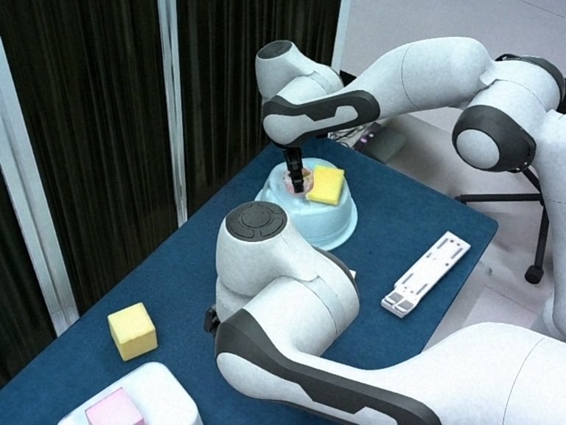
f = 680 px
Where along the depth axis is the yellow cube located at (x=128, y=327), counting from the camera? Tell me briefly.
Around 131.0cm.

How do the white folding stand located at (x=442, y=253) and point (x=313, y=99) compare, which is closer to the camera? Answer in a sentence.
The nearer one is point (x=313, y=99).

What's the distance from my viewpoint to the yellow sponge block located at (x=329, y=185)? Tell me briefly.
154.3cm or so.

